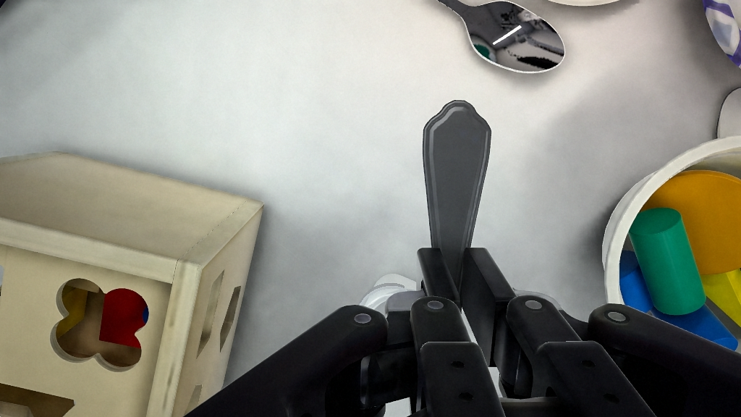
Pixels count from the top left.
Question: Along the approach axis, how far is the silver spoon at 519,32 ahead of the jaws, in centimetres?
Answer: 18.1

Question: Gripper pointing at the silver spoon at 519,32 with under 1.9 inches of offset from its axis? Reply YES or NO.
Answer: NO

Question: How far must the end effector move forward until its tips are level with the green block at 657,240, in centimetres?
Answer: 10.9

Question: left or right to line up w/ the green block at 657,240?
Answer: right

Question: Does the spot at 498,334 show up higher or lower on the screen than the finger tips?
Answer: lower

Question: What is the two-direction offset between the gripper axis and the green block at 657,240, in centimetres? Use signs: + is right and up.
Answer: 14.0, -3.5

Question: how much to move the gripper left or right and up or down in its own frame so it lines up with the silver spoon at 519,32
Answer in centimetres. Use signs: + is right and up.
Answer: 7.2, 7.7

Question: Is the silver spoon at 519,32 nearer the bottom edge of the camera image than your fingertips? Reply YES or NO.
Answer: NO

